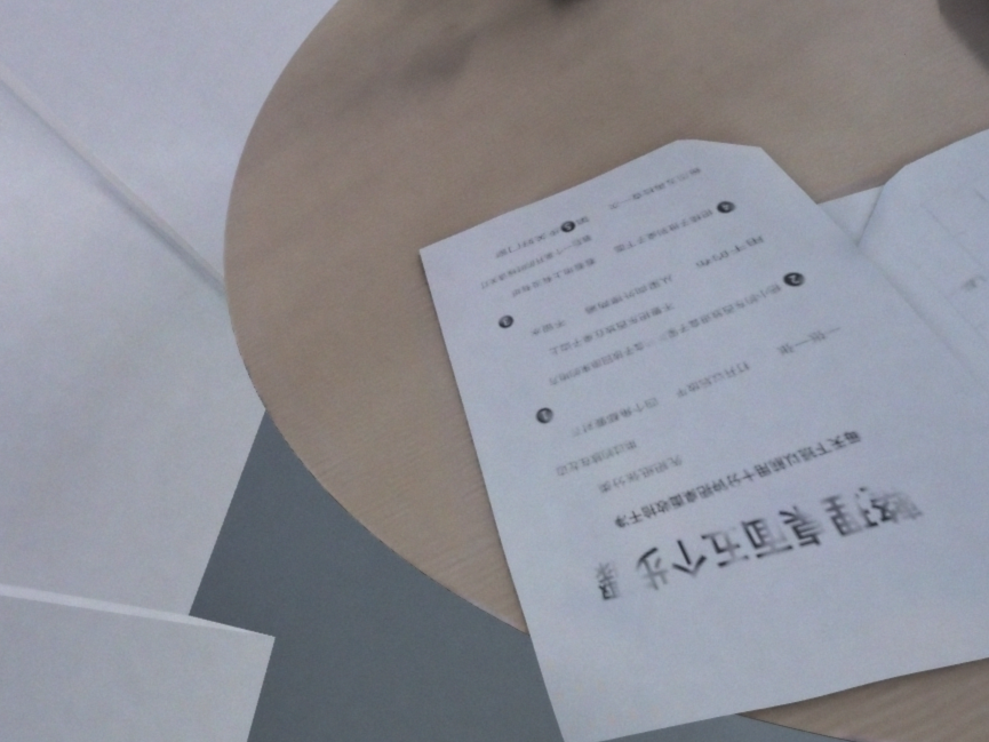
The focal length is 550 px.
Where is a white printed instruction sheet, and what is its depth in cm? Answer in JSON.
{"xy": [806, 432], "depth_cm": 23.5}
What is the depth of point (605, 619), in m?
0.226
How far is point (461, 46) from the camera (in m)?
0.459
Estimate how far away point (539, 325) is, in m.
0.304
